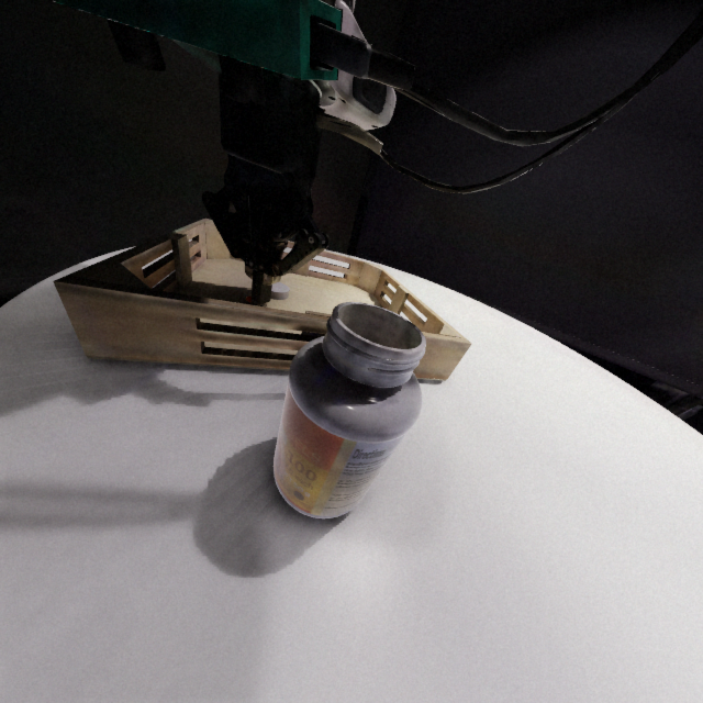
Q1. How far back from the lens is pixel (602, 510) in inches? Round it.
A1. 6

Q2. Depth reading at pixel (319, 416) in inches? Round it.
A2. 3

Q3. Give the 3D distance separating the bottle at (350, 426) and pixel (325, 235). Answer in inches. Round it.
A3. 8

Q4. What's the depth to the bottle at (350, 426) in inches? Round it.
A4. 3

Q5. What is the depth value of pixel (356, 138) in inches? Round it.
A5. 7

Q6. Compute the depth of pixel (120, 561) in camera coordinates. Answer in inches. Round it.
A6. 3

